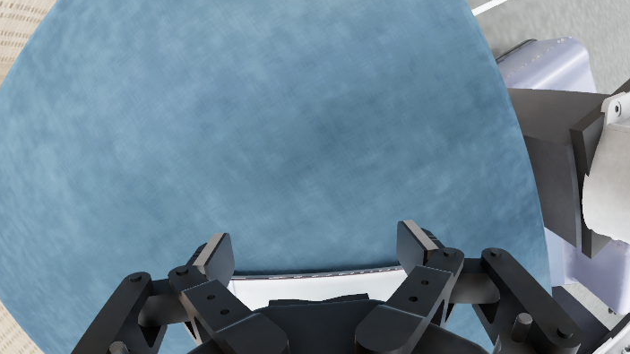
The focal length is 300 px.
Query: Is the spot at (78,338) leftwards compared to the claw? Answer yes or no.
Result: Yes.
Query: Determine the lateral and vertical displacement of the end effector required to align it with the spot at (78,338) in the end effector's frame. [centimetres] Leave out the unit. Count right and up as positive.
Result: (-31.2, -20.0)
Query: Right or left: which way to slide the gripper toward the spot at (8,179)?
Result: left
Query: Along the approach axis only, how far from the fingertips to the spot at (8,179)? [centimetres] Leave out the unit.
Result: 6.9
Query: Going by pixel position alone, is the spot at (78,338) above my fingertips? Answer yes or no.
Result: No.
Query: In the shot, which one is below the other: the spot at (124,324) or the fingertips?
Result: The spot at (124,324).
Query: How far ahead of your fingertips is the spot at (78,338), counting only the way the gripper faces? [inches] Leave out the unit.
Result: 3.2
